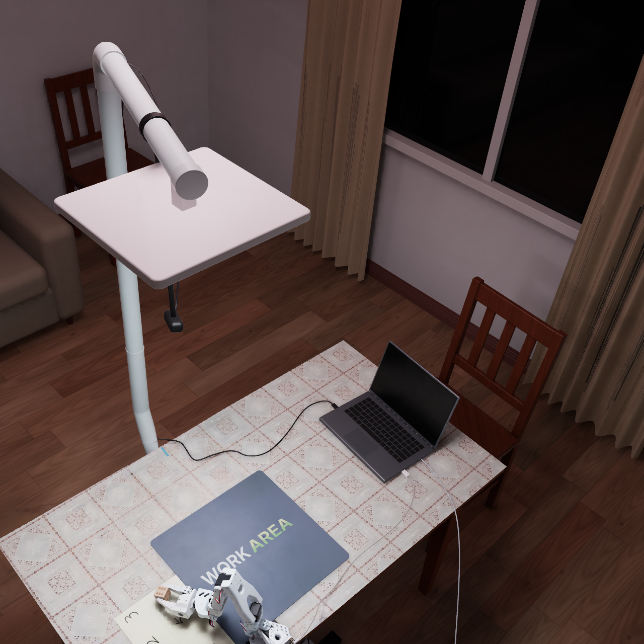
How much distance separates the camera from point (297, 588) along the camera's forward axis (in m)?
2.014

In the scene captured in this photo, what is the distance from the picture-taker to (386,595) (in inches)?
112.09

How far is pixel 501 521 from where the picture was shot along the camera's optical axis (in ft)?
10.339

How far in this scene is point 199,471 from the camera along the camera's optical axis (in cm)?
228.9

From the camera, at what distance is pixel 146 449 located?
7.771ft

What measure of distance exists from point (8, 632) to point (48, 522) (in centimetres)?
79.6

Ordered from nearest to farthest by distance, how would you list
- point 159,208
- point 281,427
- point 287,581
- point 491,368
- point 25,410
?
point 159,208
point 287,581
point 281,427
point 491,368
point 25,410

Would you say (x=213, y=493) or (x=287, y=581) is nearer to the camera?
(x=287, y=581)

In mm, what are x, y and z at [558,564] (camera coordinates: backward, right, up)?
(-3016, 945, -967)

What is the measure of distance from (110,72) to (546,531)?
8.246 feet

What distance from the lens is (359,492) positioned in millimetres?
2277

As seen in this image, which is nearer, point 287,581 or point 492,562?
point 287,581

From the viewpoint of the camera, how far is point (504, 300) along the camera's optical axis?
2.779m

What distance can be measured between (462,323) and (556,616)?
115.7 cm

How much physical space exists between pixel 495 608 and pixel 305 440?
108.3 cm

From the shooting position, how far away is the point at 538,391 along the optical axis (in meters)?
2.774

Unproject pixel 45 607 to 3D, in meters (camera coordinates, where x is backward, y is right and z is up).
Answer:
(-1.921, -0.704, -0.725)
